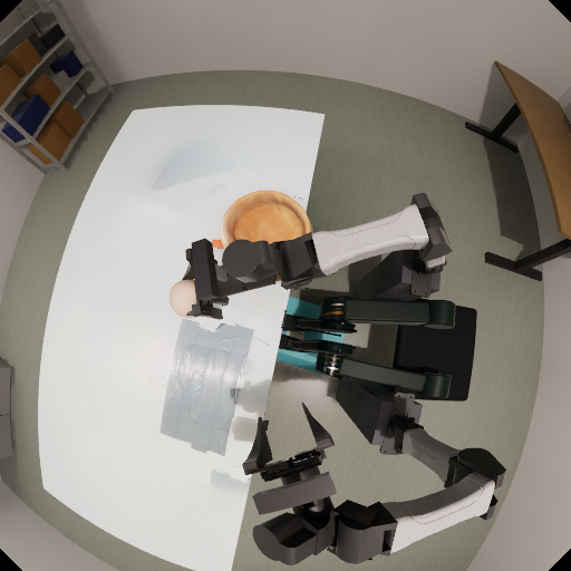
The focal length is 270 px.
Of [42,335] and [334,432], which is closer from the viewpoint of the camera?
[334,432]

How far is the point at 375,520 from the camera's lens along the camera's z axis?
0.23 m

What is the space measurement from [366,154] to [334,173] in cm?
30.6

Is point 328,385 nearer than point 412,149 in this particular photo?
Yes

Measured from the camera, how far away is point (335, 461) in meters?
1.25

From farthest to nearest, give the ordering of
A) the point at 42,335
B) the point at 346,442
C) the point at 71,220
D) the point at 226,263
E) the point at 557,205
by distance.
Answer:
the point at 71,220 > the point at 42,335 > the point at 346,442 > the point at 557,205 > the point at 226,263

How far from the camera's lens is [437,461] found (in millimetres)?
386

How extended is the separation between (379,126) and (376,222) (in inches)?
70.81

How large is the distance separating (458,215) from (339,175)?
34.66 inches

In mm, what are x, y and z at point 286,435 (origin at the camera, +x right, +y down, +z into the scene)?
(3, 811, 1293)

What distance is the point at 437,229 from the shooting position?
36.0 centimetres

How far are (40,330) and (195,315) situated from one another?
79.69 inches

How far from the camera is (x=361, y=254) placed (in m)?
0.41

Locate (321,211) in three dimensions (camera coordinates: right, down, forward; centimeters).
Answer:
(21.7, -44.3, 154.8)

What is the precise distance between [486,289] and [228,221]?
1684mm

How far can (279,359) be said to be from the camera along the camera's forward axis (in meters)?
1.38

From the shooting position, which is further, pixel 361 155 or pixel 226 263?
pixel 361 155

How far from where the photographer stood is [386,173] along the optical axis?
160.2cm

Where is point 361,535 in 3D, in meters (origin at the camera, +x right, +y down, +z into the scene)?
(0.088, 0.290, 0.204)

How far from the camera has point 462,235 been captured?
1.50 m

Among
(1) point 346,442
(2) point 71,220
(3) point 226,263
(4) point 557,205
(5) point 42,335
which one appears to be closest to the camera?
(3) point 226,263

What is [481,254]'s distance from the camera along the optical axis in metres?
1.48

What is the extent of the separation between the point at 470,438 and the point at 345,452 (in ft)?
2.82
